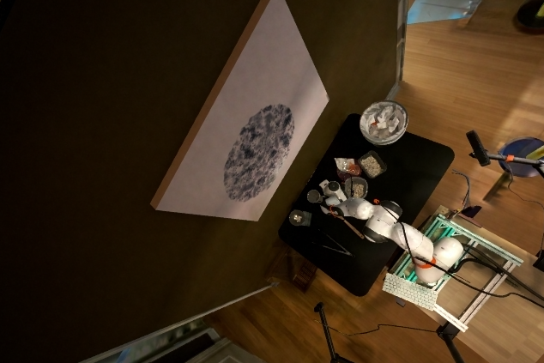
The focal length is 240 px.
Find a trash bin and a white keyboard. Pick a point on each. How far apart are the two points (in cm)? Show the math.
Trash bin: at (371, 111), depth: about 160.5 cm
White keyboard: at (395, 281), depth: about 149.0 cm
Offset in the image plane: about 111.4 cm
Depth offset = 160.5 - 149.0 = 11.5 cm
Total distance = sqrt(offset in the image plane^2 + depth offset^2) = sqrt(111.4^2 + 11.5^2) = 112.0 cm
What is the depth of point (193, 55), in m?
0.747
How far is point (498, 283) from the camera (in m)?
1.281
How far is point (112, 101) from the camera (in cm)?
64.4
